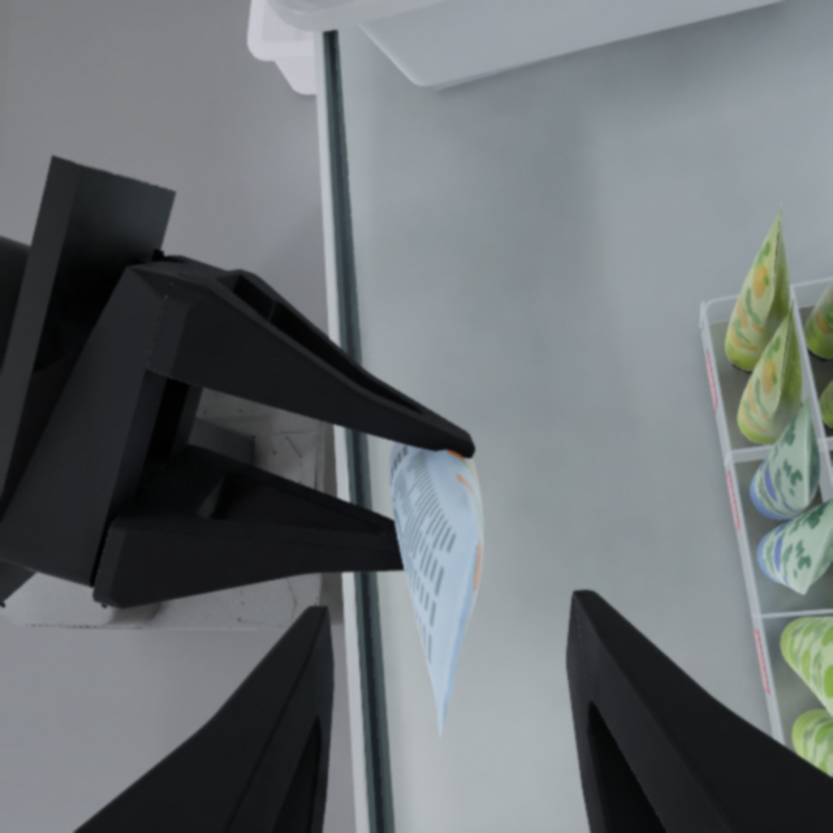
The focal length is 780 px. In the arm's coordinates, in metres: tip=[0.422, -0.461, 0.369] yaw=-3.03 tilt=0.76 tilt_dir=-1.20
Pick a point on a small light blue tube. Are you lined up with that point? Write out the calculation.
Small light blue tube: at (447, 532)
Where the gripper would land if lowered vertically: (576, 610)
Error right in the picture ≈ -0.005 m
Error up in the picture ≈ 0.017 m
Picture right, in the arm's axes = (cos(yaw), sin(yaw)) = (cos(-3.03), sin(-3.03)) = (-0.994, -0.111)
Picture up, in the arm's axes = (-sin(yaw), cos(yaw)) = (0.111, -0.994)
Move = error right × picture right + error up × picture up = -0.005 × (-0.994, -0.111) + 0.017 × (0.111, -0.994) = (0.007, -0.016) m
Goal = tip + move = (0.422, -0.461) + (0.007, -0.016) = (0.429, -0.477) m
Distance to move = √(0.007² + (-0.016)²) = 0.017 m
Lined up (within 0.02 m)? 0.017 < 0.02, so yes
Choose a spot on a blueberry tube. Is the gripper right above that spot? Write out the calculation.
Blueberry tube: at (793, 457)
Where the gripper would land if lowered vertically: (576, 610)
Error right in the picture ≈ 0.081 m
Error up in the picture ≈ 0.049 m
Picture right, in the arm's axes = (cos(yaw), sin(yaw)) = (cos(-3.03), sin(-3.03)) = (-0.994, -0.111)
Picture up, in the arm's axes = (-sin(yaw), cos(yaw)) = (0.111, -0.994)
Move = error right × picture right + error up × picture up = 0.081 × (-0.994, -0.111) + 0.049 × (0.111, -0.994) = (-0.075, -0.058) m
Goal = tip + move = (0.422, -0.461) + (-0.075, -0.058) = (0.347, -0.519) m
Distance to move = √((-0.075)² + (-0.058)²) = 0.095 m
Lined up (within 0.02 m)? 0.095 ≥ 0.02, so no
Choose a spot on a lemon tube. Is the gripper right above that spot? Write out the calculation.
Lemon tube: at (767, 423)
Where the gripper would land if lowered vertically: (576, 610)
Error right in the picture ≈ 0.080 m
Error up in the picture ≈ 0.069 m
Picture right, in the arm's axes = (cos(yaw), sin(yaw)) = (cos(-3.03), sin(-3.03)) = (-0.994, -0.111)
Picture up, in the arm's axes = (-sin(yaw), cos(yaw)) = (0.111, -0.994)
Move = error right × picture right + error up × picture up = 0.080 × (-0.994, -0.111) + 0.069 × (0.111, -0.994) = (-0.072, -0.077) m
Goal = tip + move = (0.422, -0.461) + (-0.072, -0.077) = (0.350, -0.538) m
Distance to move = √((-0.072)² + (-0.077)²) = 0.105 m
Lined up (within 0.02 m)? 0.105 ≥ 0.02, so no
